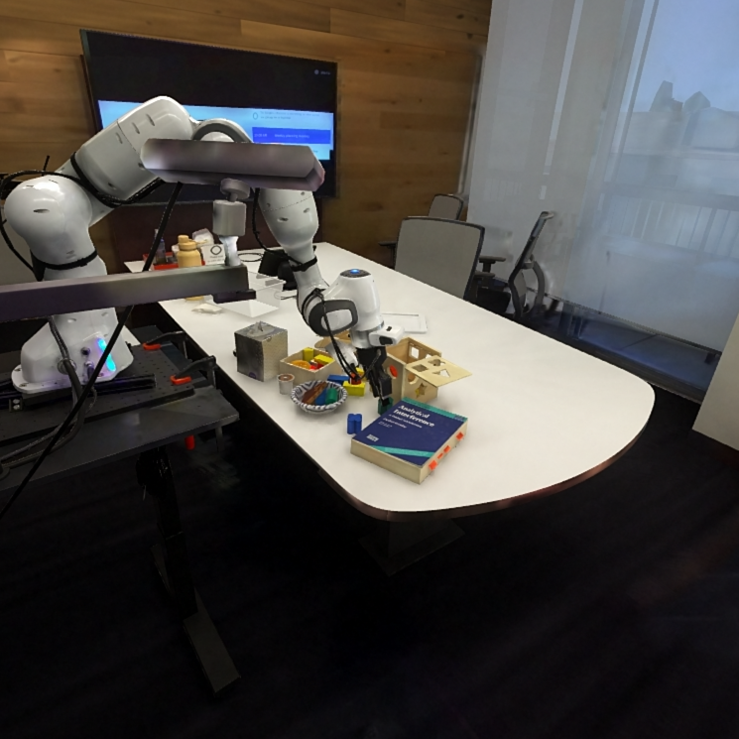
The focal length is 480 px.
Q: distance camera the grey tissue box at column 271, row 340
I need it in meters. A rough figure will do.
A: about 1.4 meters
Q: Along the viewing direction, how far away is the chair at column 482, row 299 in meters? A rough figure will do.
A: about 3.0 meters
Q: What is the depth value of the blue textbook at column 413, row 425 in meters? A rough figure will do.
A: about 1.2 meters
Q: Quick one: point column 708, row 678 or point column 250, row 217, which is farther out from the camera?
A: point column 250, row 217
